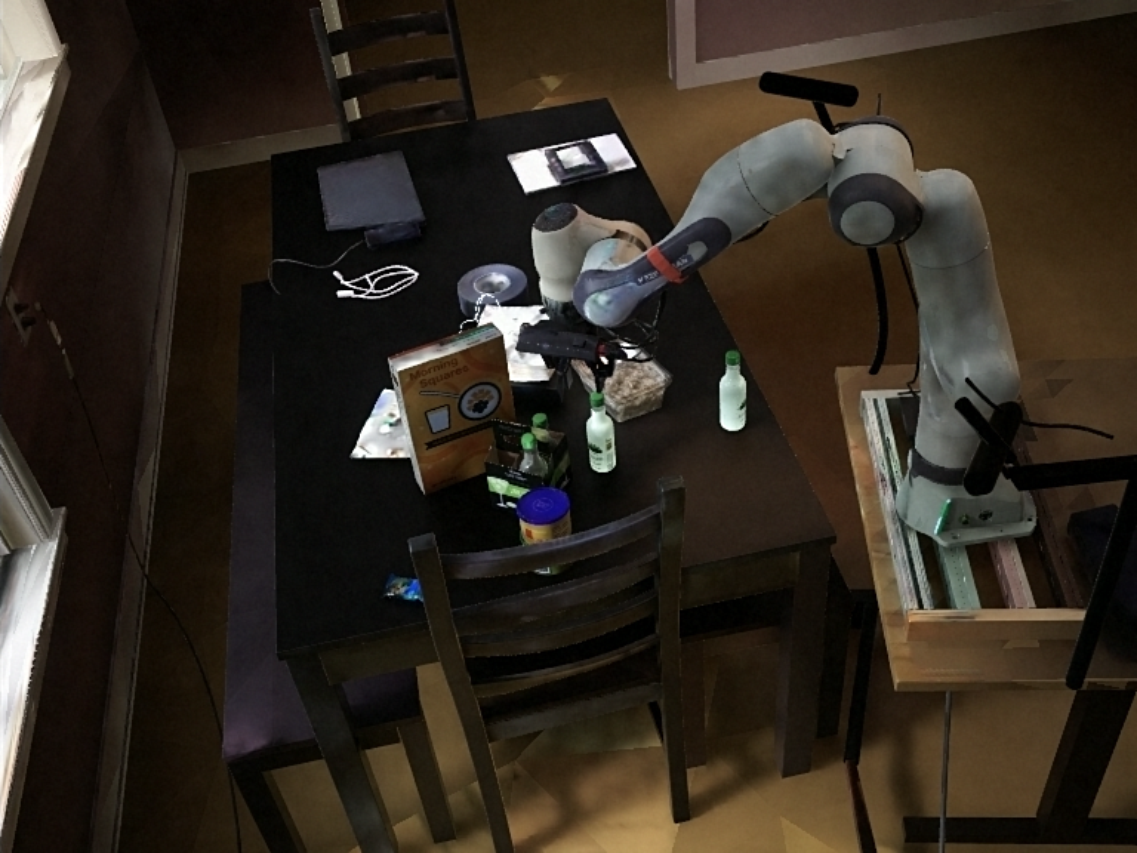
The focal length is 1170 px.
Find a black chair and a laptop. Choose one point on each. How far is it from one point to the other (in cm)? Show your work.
Black chair: at (549, 676), depth ≈ 200.9 cm
Laptop: at (356, 182), depth ≈ 301.8 cm
Difference across the image ≈ 117.9 cm
Depth difference = 301.8 − 200.9 = 100.9 cm
Straight-line distance = √(difference across the image² + depth difference²) = √(117.9² + 100.9²) = 155.2 cm
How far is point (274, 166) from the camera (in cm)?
316.2
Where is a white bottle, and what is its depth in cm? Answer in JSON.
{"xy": [730, 410], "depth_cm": 216.6}
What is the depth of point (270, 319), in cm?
312.5
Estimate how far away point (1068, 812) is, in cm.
214.1
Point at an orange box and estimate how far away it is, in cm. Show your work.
Pixel: (455, 416)
Opposite edges: (402, 422), (512, 394)
Span in the image = √((512 − 402)² + (422 − 394)²) = 114 px
Physical span ≈ 20.1 cm
Depth = focal length × physical span / span in the image = 1170 × 20.1 / 114 = 206.3 cm
